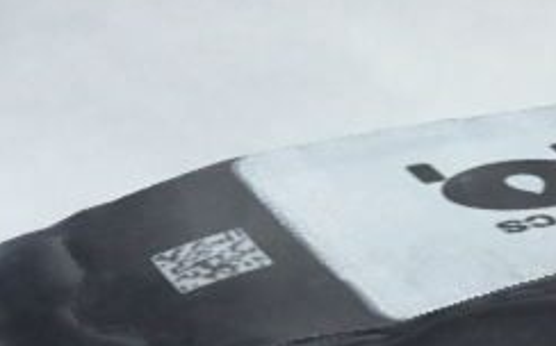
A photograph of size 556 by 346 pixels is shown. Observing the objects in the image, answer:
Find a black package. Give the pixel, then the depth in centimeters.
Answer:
[219, 303], 28.8 centimeters

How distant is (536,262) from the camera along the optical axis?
28.7 centimetres

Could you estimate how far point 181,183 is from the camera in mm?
321

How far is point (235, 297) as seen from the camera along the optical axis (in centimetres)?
28.8

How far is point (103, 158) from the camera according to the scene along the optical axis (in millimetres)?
415

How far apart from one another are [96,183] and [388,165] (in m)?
0.10

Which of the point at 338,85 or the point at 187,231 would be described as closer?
the point at 187,231

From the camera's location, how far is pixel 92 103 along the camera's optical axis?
0.44 m

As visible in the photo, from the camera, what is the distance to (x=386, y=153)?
1.060 feet

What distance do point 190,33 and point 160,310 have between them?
7.99 inches

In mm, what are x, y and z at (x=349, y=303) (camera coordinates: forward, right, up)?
(283, 8, -15)

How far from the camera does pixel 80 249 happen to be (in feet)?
1.02

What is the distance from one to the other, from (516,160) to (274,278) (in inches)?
1.77

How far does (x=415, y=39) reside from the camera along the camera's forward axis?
48.7 centimetres

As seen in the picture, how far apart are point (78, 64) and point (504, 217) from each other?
0.18m

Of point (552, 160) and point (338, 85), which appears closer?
point (552, 160)

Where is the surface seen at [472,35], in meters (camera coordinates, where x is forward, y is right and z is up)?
(0.491, 0.039, 0.028)
